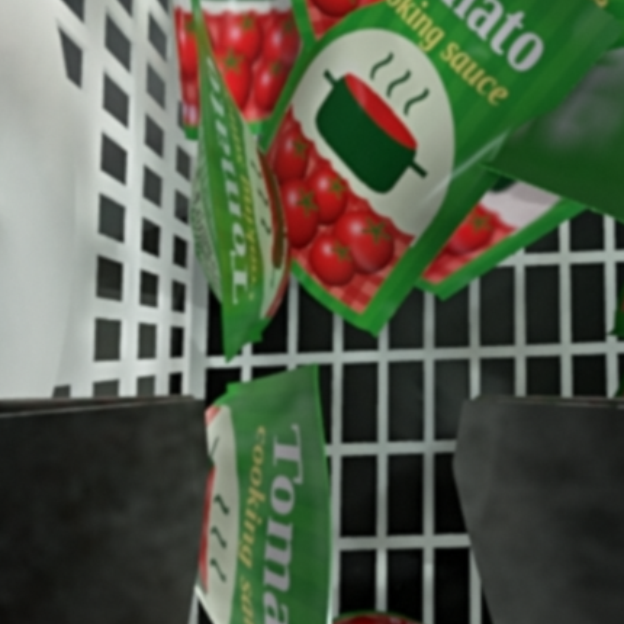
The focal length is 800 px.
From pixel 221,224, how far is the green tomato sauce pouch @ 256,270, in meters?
Somewhere around 0.040 m.
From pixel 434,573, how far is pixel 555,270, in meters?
Somewhere around 0.150 m.
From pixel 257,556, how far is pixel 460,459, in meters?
Somewhere around 0.159 m.
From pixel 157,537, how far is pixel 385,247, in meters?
Somewhere around 0.263 m.
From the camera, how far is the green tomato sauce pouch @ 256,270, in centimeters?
Estimated at 26.3 cm.
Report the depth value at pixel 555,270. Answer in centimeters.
Close to 37.9 cm.
